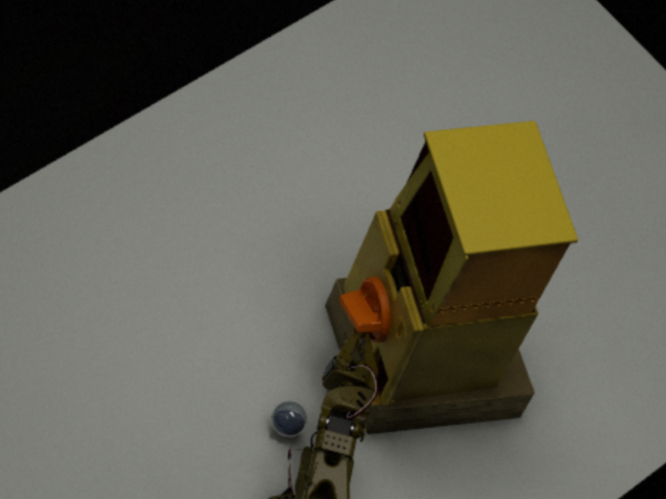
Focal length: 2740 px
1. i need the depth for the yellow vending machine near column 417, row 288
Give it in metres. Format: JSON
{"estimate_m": 3.66}
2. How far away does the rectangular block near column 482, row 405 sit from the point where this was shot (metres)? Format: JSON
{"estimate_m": 3.86}
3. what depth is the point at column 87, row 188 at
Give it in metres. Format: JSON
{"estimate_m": 3.97}
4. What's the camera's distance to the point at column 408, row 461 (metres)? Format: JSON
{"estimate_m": 3.85}
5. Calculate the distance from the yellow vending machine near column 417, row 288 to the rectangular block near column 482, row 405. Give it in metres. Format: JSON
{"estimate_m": 0.28}
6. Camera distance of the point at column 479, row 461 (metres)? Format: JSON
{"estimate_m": 3.87}
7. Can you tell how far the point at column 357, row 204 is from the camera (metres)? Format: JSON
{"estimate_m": 4.06}
